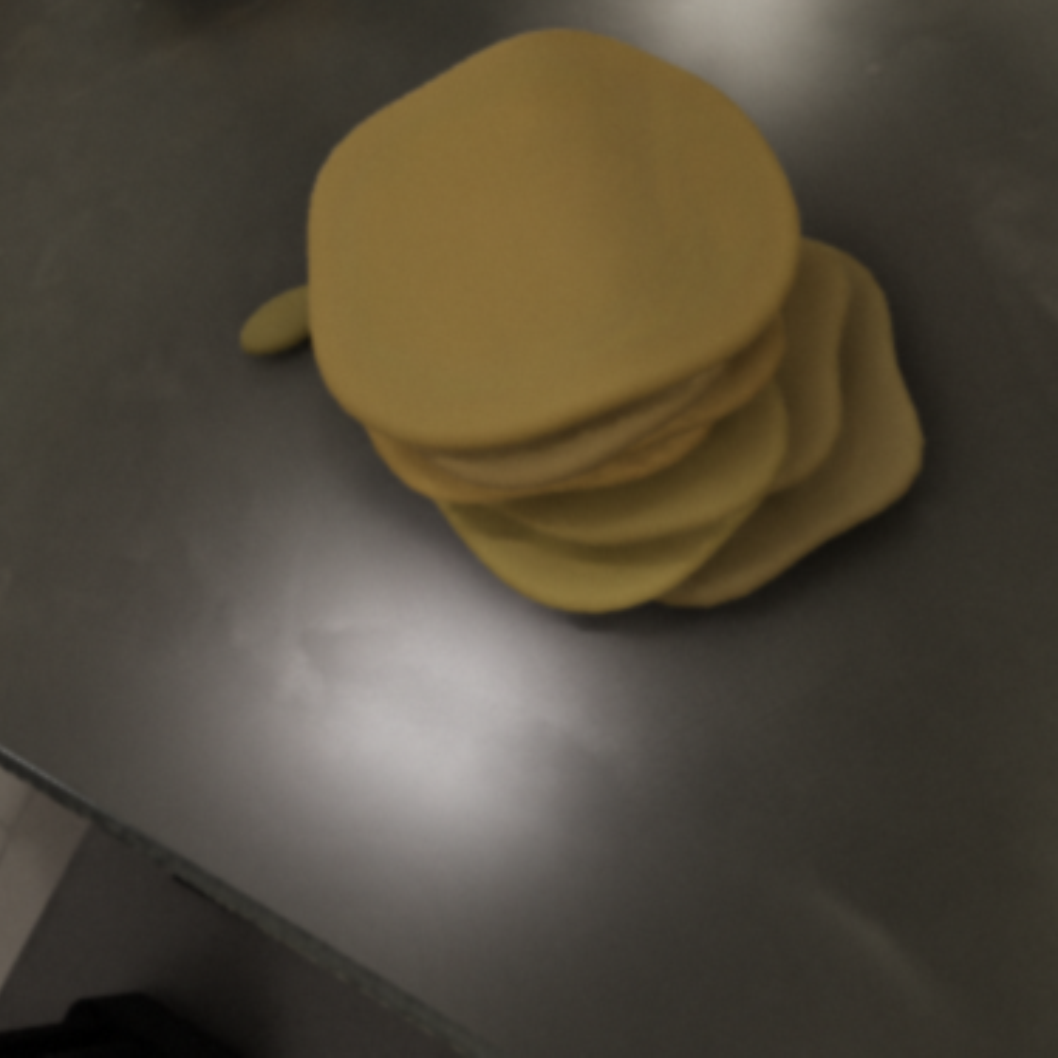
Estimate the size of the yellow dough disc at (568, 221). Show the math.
Actual span ≈ 7.3 cm
Edges: (308, 325), (766, 142)
Span in the image = sqrt((766 - 308)^2 + (325 - 142)^2) = 493 px
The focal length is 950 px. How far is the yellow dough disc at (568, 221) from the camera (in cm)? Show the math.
Distance = focal length * actual span / span in the image = 950 * 7.3 / 493 = 14.1 cm
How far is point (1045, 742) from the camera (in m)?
0.130
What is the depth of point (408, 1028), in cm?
78.5
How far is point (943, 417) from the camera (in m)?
0.152
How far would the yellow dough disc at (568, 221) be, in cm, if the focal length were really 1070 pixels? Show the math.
Distance = focal length * actual span / span in the image = 1070 * 7.3 / 493 = 15.8 cm
